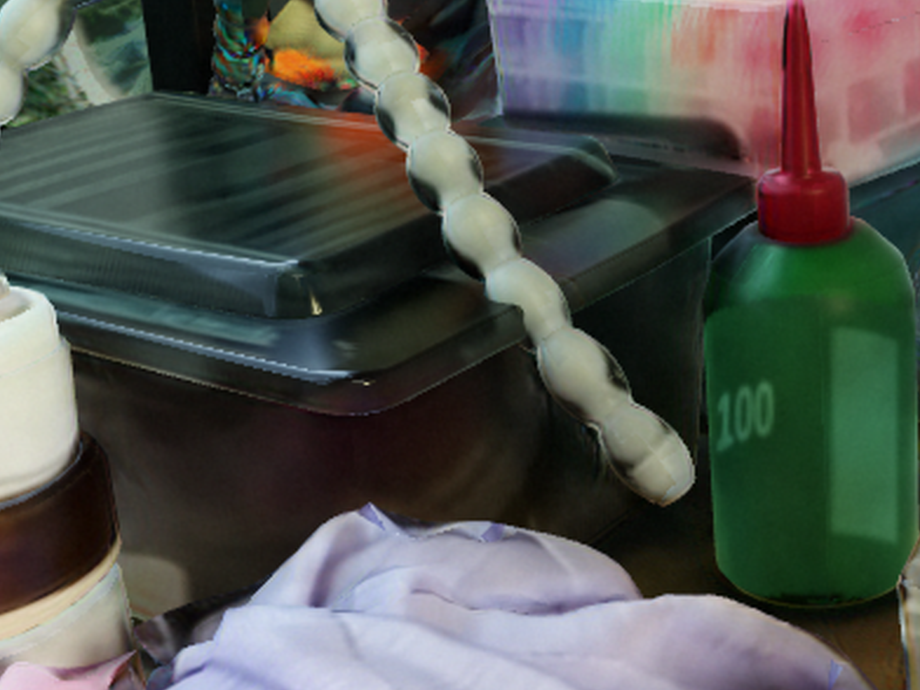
Question: How far is the green bottle seen at [827, 486] from where the picture was taken? Reply in plain English.
Answer: The distance from the camera to the green bottle seen at [827, 486] is 0.438 m.

Question: Estimate the green bottle seen at [827, 486]'s real width, not how big it looks in the image. Reply in plain English.
Answer: The green bottle seen at [827, 486] is roughly 0.046 m across.

Question: How long is the green bottle seen at [827, 486] in reality? Reply in plain English.
Answer: The estimate for the length of the green bottle seen at [827, 486] is 0.082 m.

